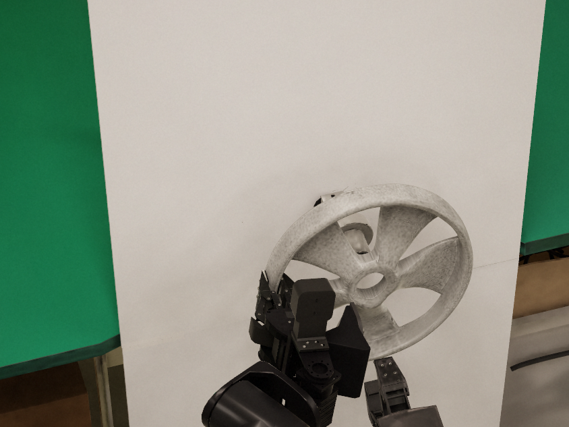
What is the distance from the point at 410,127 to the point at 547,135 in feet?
1.55

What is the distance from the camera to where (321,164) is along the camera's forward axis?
273.1cm

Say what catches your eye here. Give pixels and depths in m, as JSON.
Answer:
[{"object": "gray spoked wheel", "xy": [313, 246], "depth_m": 2.638}]

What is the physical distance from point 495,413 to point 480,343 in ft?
0.64

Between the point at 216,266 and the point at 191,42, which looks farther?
the point at 216,266

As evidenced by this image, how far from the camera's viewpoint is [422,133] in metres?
2.75

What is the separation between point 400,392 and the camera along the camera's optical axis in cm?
268.0

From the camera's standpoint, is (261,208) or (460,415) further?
(460,415)

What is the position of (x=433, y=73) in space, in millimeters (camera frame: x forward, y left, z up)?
(2676, -200, 189)

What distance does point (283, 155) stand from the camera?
2697mm

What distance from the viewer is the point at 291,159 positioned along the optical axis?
2.71 metres

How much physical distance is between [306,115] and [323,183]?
13.5 centimetres

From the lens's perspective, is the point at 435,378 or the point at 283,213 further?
the point at 435,378

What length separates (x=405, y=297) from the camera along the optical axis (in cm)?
297.5

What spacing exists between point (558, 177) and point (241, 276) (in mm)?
560

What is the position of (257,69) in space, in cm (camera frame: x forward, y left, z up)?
(257.5, 3.5, 18.7)

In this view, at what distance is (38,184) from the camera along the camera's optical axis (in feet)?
10.09

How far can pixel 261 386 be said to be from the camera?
2481 millimetres
